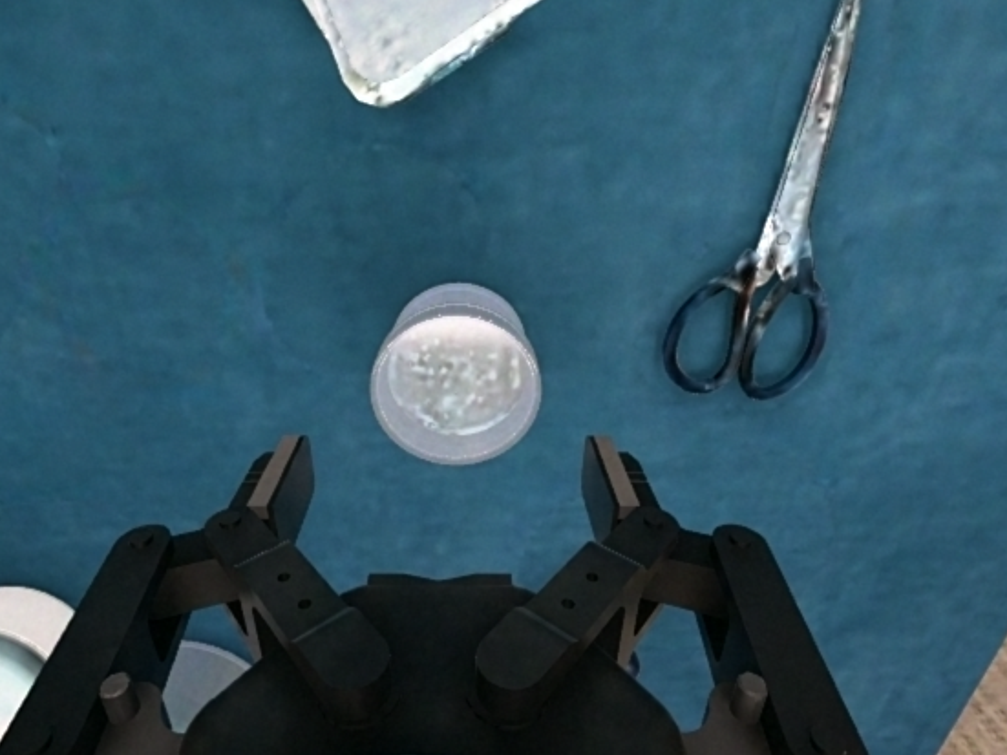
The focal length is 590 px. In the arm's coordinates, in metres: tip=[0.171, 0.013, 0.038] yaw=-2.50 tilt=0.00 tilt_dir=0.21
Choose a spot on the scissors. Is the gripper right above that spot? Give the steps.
Scissors: at (788, 231)
Where the gripper would land: (450, 407)
Offset right in the picture ≈ 0.128 m
Offset up in the picture ≈ 0.056 m
Picture right, in the arm's axes = (cos(yaw), sin(yaw)) = (cos(-2.50), sin(-2.50)) = (-0.801, -0.598)
Picture up, in the arm's axes = (-sin(yaw), cos(yaw)) = (0.598, -0.801)
Move = offset right * picture right + offset up * picture up = 0.128 * (-0.801, -0.598) + 0.056 * (0.598, -0.801) = (-0.069, -0.121) m
Goal = tip + move = (0.171, 0.013) + (-0.069, -0.121) = (0.102, -0.108) m
Length of the move = sqrt((-0.069)^2 + (-0.121)^2) = 0.139 m
Lined up (within 0.02 m)? 0.139 >= 0.02, so no
